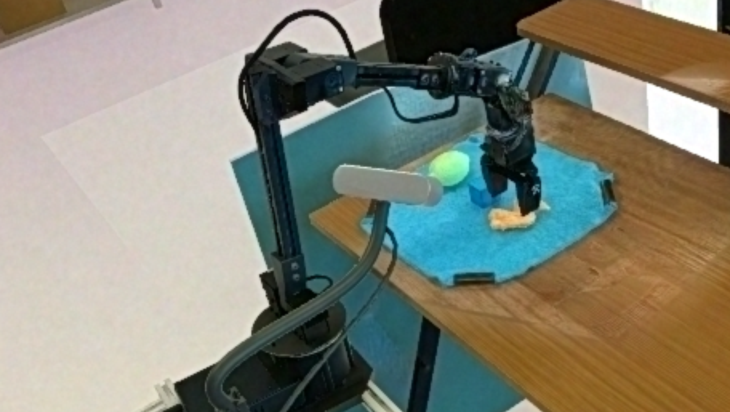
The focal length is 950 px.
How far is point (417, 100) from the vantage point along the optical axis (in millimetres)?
1452

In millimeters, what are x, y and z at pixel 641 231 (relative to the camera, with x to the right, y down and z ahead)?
(325, 30, 1102)

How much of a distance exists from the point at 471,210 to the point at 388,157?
285mm

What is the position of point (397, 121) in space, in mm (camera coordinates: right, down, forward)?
(50, -129, 1448)

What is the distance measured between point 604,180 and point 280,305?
17.55 inches

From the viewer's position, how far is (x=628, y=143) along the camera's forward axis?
1266mm

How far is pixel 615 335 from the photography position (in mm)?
967

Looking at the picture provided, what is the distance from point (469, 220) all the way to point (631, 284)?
240 millimetres

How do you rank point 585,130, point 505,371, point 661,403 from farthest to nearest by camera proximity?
1. point 585,130
2. point 505,371
3. point 661,403

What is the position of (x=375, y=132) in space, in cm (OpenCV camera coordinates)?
(1.6, -11.1, 143.4)

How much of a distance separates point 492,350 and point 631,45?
0.479 metres

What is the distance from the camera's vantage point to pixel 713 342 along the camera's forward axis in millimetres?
929

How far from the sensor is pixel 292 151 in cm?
137.2

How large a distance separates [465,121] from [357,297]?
13.16 inches

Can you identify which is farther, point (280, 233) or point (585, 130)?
point (585, 130)

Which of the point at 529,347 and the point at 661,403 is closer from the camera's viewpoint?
the point at 661,403

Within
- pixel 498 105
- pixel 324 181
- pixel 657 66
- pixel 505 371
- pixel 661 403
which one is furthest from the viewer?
pixel 324 181

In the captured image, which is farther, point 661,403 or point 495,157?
point 495,157

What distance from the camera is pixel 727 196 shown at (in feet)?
3.680

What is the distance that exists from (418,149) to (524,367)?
59.4 cm

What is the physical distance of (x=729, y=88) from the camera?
3.548ft

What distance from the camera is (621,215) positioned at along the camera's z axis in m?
1.136

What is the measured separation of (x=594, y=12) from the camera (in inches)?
52.56
